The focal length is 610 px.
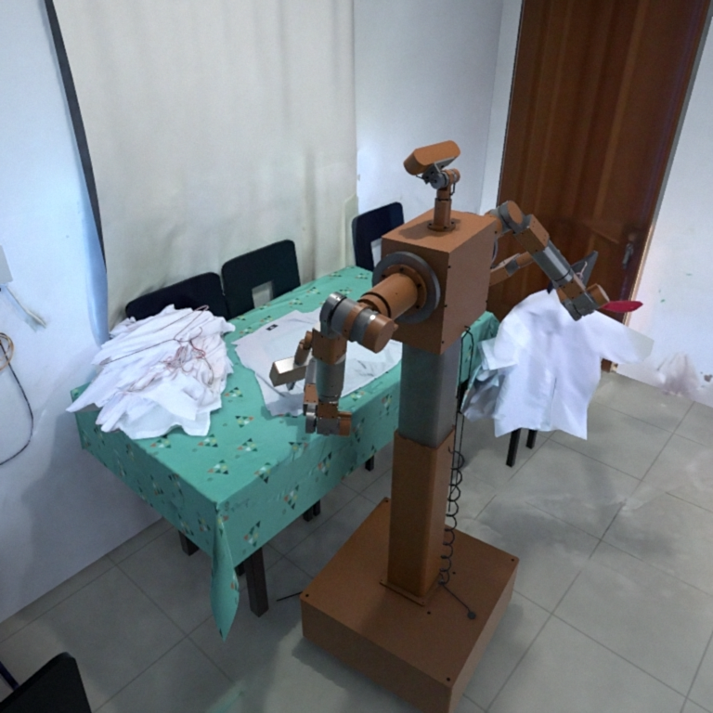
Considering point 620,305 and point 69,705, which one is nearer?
point 69,705

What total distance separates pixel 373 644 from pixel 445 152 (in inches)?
57.28

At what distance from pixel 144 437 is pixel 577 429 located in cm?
165.3

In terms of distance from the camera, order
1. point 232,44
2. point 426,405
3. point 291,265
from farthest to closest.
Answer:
point 291,265 > point 232,44 > point 426,405

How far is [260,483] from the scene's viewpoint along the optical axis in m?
1.70

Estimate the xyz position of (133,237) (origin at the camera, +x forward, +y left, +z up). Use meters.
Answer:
(2.054, 0.758, 0.405)

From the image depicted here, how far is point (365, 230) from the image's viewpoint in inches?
117.51

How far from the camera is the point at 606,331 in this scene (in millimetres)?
2342

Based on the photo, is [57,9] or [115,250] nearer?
[57,9]

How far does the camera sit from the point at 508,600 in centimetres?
219.4

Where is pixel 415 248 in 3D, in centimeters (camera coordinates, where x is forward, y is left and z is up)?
(133.5, -13.0, 23.9)

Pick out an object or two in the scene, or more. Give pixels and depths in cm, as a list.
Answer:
- white shirts (562,372): 237.8 cm
- black chair (283,280): 266.6 cm

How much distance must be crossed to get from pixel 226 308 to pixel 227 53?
3.050 feet

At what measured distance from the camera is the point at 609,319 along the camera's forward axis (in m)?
2.35

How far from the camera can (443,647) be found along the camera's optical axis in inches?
73.11

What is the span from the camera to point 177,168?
82.43 inches

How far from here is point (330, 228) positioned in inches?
109.58

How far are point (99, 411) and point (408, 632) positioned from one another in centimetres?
120.1
